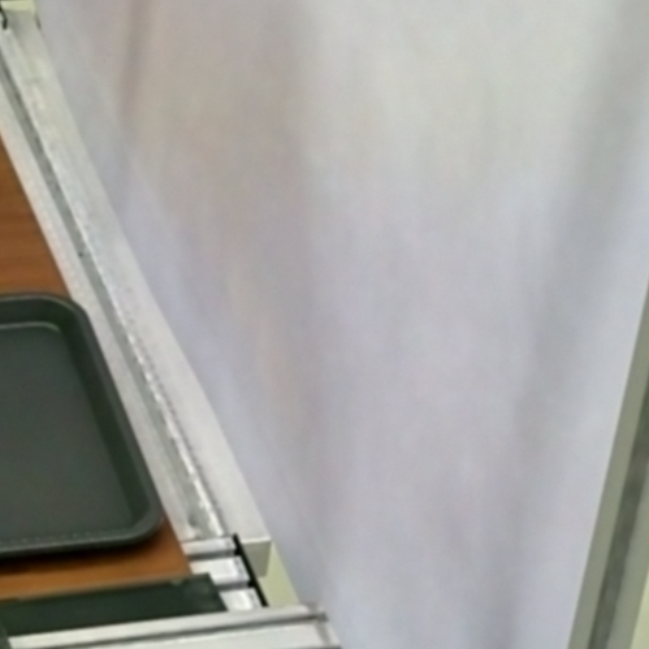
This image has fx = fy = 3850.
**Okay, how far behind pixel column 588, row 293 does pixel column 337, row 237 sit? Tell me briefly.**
Estimated 0.36 m.

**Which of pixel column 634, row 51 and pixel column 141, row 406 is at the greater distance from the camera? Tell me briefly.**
Pixel column 141, row 406.

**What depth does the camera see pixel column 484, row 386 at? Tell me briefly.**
Somewhere near 2.06 m.

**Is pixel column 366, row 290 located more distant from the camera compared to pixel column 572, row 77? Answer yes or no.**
yes

